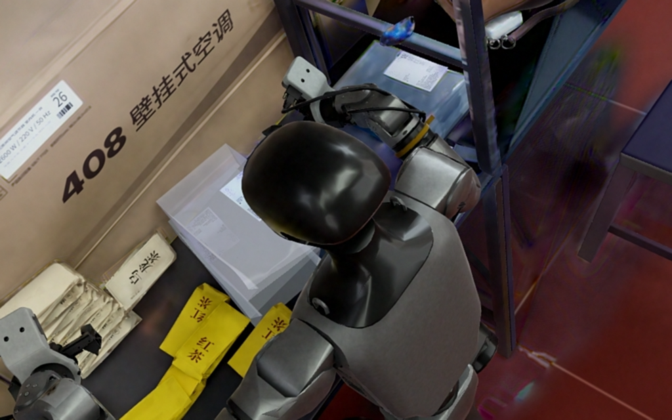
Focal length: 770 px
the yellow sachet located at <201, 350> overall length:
0.12m
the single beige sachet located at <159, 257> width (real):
0.06m
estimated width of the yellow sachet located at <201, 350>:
0.06m
